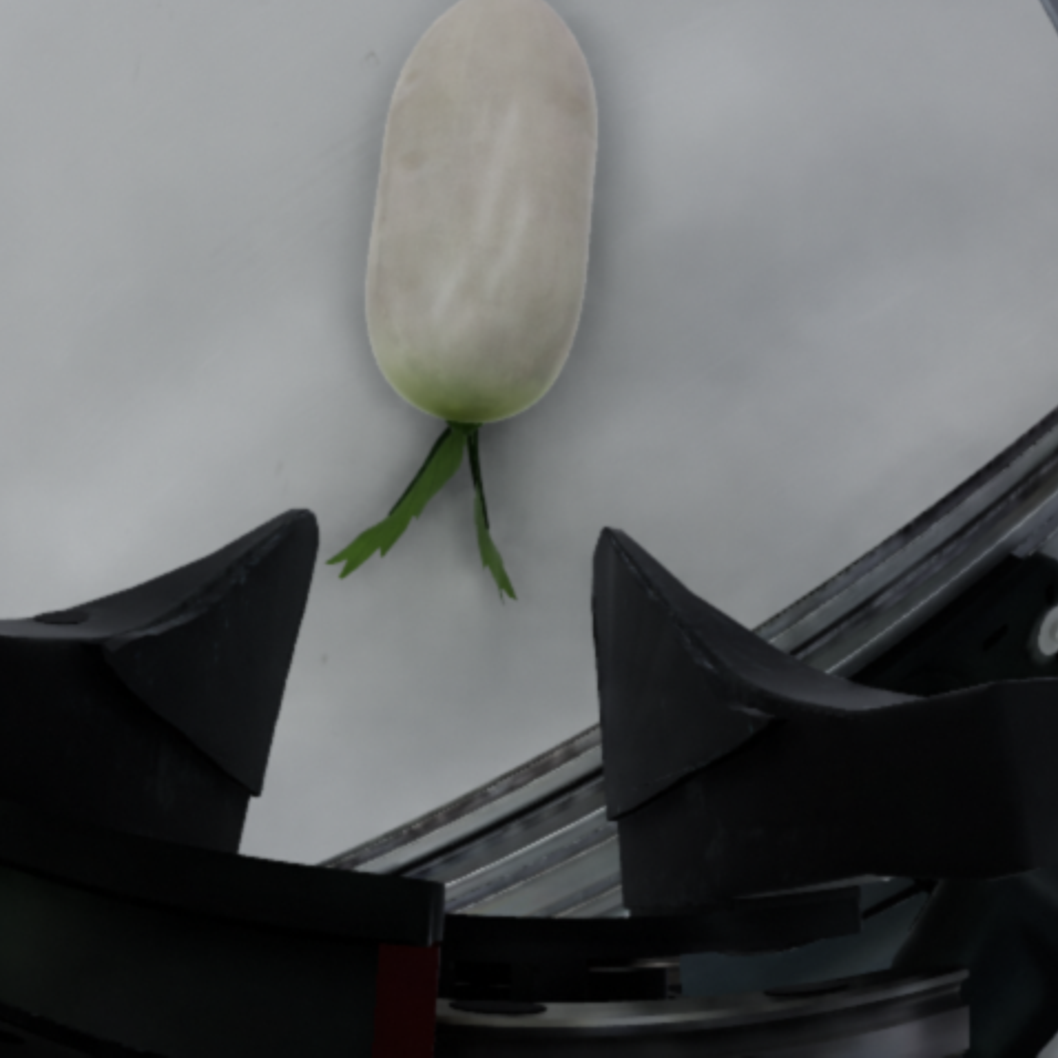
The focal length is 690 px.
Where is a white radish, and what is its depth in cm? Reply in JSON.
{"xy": [503, 229], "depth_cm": 14.9}
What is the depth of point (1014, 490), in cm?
25.5
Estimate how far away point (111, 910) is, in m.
0.026
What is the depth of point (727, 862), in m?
0.073
